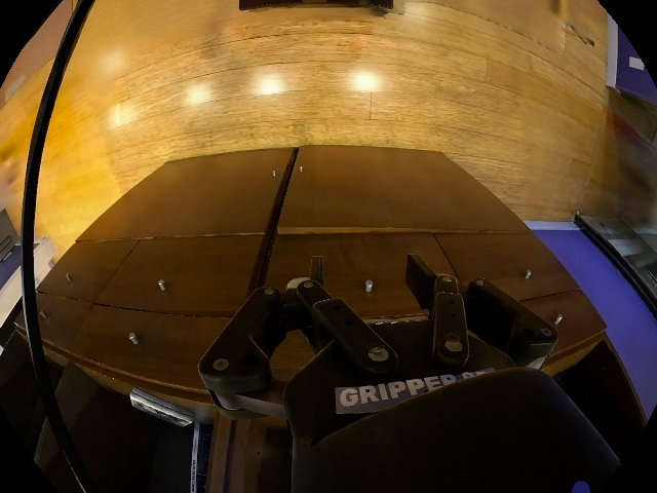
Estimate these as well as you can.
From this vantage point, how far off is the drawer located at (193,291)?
About 39.9 centimeters from the camera.
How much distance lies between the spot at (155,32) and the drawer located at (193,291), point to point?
About 127.7 centimeters, straight-line.
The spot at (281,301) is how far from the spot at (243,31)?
120.4 centimeters or so.
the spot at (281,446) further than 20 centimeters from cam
Yes.
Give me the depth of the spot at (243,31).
The spot at (243,31) sits about 76.0 centimeters away.
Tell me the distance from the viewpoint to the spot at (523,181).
Depth: 120.5 centimeters.
